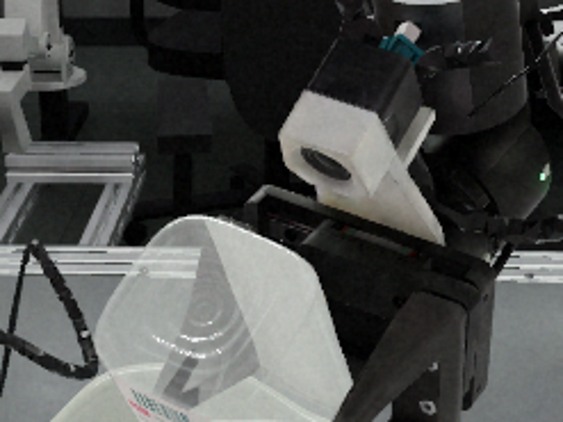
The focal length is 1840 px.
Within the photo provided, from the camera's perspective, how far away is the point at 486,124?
2.398 feet

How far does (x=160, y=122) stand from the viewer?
2.444 metres

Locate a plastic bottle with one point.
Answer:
(251,386)

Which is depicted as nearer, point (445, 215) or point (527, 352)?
point (445, 215)

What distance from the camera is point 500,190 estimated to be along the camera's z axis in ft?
2.443

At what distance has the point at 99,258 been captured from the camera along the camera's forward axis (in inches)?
70.89

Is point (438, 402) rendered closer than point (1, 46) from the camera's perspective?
Yes

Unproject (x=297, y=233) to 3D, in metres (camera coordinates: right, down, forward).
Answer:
(0.006, 0.009, 0.709)

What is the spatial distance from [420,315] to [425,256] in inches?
1.23

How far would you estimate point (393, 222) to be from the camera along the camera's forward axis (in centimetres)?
69.5

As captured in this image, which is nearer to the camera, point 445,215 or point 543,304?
point 445,215

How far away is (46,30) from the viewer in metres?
1.915

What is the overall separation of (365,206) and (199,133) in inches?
67.29

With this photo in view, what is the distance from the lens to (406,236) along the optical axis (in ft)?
2.278

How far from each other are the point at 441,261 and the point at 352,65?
89mm

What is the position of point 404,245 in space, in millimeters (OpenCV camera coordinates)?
(46, 13, 691)

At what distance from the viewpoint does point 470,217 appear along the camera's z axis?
71.2 centimetres

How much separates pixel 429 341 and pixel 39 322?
102.9 centimetres
